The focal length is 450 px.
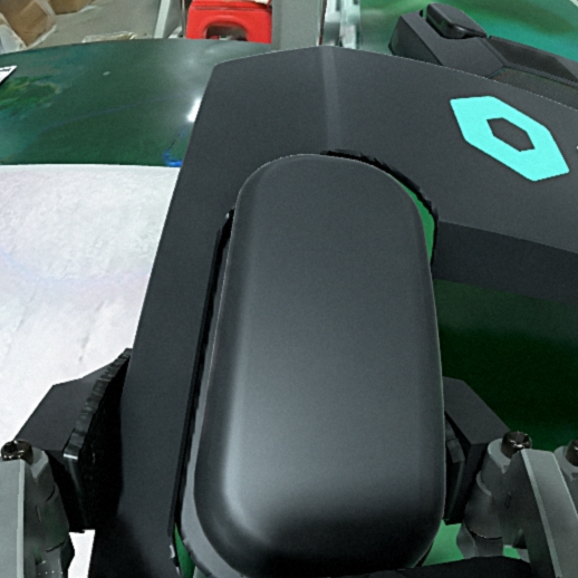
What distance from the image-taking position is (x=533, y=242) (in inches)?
4.13

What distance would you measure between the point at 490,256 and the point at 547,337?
0.19 meters

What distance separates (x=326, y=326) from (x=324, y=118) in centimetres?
7.0

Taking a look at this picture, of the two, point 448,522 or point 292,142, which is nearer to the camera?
point 448,522

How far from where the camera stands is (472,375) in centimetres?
23.7

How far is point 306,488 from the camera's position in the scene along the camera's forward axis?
6.3cm

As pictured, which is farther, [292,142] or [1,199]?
[1,199]

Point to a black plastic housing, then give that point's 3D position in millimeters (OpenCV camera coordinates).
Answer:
(296, 206), at (2, -17, 94)

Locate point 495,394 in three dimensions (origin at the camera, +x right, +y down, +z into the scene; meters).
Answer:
(0.116, 0.054, 0.231)

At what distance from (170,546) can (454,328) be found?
21.9 centimetres

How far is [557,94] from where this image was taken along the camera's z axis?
331 mm

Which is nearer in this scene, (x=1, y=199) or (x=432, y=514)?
(x=432, y=514)

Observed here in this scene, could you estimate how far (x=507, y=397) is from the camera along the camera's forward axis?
230 millimetres

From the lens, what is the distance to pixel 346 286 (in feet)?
0.28

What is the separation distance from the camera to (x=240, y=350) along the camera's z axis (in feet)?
0.24

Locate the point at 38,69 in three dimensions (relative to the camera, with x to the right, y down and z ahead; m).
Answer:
(-0.272, -0.266, 0.428)

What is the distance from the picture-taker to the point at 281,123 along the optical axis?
5.09 inches

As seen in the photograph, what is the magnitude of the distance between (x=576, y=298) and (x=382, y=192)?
0.06m
